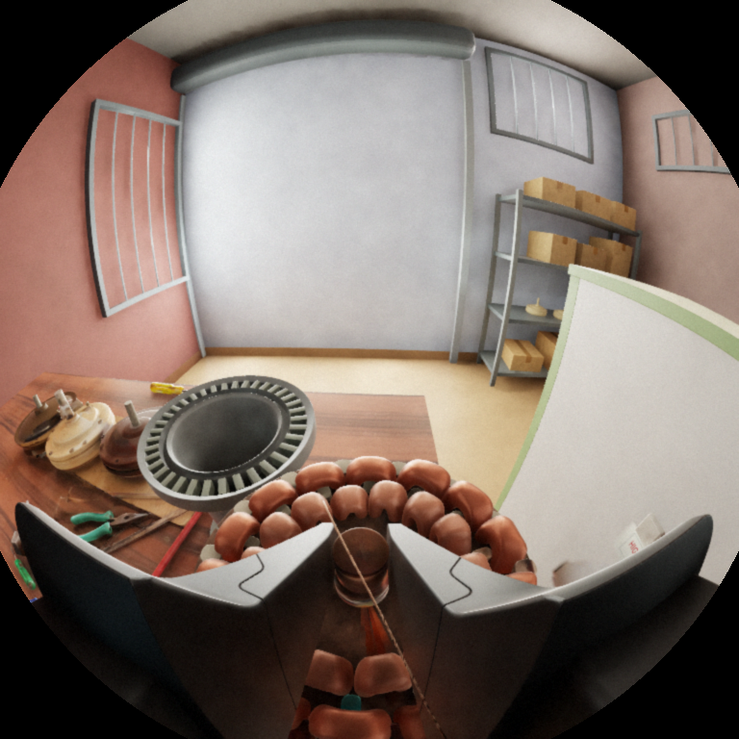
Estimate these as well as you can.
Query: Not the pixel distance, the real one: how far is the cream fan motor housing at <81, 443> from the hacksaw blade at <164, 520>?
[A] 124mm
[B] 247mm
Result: B
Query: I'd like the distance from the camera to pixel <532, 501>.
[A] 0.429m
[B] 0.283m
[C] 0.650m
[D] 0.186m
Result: C
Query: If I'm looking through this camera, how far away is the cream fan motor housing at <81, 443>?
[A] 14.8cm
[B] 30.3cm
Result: B
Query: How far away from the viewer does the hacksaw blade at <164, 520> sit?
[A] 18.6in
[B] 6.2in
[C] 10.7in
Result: C
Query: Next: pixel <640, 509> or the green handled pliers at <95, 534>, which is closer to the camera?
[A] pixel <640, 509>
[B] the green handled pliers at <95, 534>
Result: B
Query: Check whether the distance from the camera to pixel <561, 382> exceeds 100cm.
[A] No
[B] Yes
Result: A
